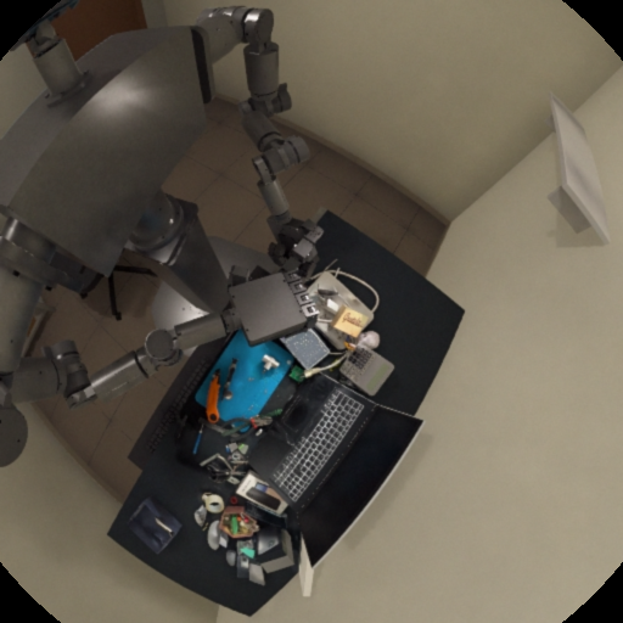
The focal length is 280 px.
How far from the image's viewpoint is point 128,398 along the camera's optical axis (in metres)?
1.386

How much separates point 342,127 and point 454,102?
34.10 inches

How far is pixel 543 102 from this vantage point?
0.716 m

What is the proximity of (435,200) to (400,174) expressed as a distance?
319 millimetres

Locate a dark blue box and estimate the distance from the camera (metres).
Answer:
(145,528), 0.641 metres

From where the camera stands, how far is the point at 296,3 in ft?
2.877

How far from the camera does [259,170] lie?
53.8cm

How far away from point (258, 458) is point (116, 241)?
702 mm

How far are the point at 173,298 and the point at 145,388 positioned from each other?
0.705 m

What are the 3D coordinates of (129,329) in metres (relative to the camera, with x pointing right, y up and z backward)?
(-1.146, -0.111, -1.473)

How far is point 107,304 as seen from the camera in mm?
1478

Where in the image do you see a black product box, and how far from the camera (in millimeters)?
(273, 540), 623 millimeters

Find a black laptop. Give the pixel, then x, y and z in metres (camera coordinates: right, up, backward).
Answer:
[336, 437], at (0.067, -0.340, -0.690)

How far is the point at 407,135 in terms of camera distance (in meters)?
1.468

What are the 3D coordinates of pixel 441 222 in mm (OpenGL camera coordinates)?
(1027, 709, -1940)

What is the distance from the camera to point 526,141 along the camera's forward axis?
3.179ft

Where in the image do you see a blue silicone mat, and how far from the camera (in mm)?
(240, 380), 813 mm

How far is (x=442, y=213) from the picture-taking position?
6.145ft

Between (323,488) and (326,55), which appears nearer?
(323,488)

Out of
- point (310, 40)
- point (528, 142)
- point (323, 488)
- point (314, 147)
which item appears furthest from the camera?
point (314, 147)

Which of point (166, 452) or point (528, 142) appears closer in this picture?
point (166, 452)
